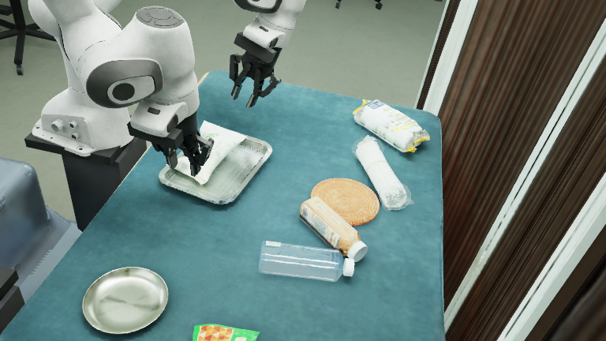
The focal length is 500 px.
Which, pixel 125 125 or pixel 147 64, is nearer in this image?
pixel 147 64

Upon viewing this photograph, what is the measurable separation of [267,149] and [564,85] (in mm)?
646

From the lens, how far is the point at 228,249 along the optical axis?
96.8cm

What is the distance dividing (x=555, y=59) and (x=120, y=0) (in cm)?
89.2

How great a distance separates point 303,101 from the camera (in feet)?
4.71

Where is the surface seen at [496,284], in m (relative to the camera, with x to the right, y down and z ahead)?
(0.385, 0.227, 0.992)

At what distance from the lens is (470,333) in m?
1.03

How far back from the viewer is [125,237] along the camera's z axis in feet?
3.15

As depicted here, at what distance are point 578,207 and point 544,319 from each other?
0.14 metres

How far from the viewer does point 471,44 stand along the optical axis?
1.33 metres

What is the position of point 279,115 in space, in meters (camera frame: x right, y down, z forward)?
(-0.063, -0.149, 1.360)

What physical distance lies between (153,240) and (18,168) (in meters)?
0.34

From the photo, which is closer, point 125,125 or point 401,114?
point 125,125

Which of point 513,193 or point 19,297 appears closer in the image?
point 19,297

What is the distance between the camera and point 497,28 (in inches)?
47.58

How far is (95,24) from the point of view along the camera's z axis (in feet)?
2.54

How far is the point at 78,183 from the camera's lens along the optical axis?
119.5 centimetres
